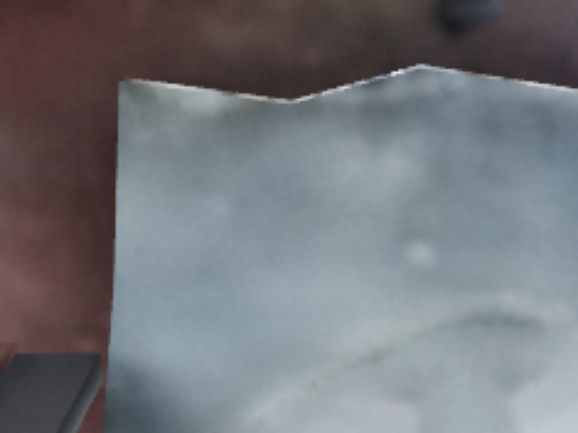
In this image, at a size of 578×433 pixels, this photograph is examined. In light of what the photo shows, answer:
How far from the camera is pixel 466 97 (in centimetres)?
11.2

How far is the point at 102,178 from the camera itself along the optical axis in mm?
135

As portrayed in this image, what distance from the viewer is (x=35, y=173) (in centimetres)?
13.6

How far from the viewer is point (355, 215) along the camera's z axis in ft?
0.381

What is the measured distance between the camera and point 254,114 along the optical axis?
0.114 m

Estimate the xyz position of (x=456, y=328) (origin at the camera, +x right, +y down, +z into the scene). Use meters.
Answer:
(0.015, 0.010, 0.118)

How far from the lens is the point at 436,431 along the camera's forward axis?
0.398 feet

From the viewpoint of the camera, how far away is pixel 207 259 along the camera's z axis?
0.119m

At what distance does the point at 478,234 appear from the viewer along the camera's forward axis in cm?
11.5

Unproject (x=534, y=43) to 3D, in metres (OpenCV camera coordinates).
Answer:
(0.023, -0.016, 0.126)

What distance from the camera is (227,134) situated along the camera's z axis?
0.378 ft
